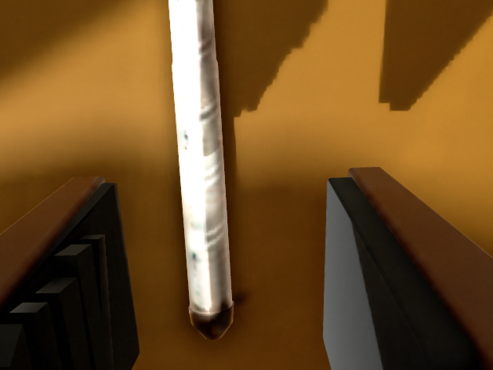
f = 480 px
how far left or right do the fingers have to go to be in line with the white pen at x=193, y=157
I need it in inches. Answer: left: 0.3 inches
Looking at the image, does point x=180, y=7 sit to the right of the end effector? Return a boolean. Answer: false
Describe the move, relative to the hand, that would put the fingertips at point x=196, y=292. I need it in inches. Answer: left: 0.3 inches, down: 1.0 inches, forward: 1.2 inches
